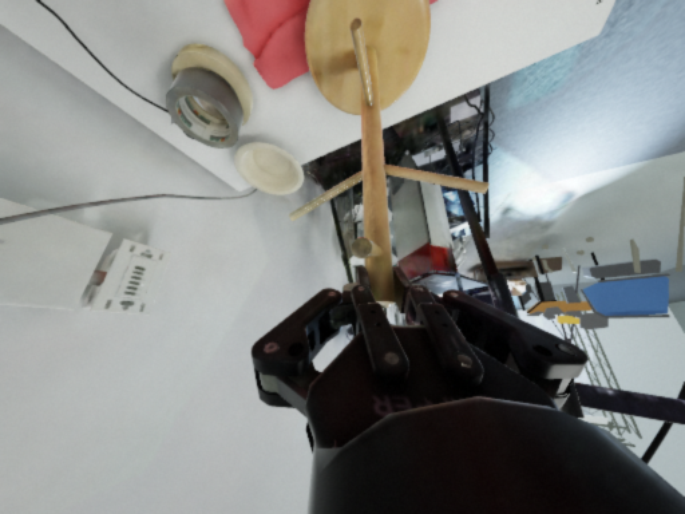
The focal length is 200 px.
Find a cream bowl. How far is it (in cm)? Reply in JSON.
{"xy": [270, 163], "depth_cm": 50.4}
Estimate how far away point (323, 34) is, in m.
0.255
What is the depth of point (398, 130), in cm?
76.8
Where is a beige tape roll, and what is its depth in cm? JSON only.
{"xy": [204, 60], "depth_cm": 30.0}
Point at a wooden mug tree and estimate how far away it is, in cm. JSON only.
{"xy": [353, 60], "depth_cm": 27.9}
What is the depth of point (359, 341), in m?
0.087
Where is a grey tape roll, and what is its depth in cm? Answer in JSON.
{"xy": [193, 82], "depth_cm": 29.3}
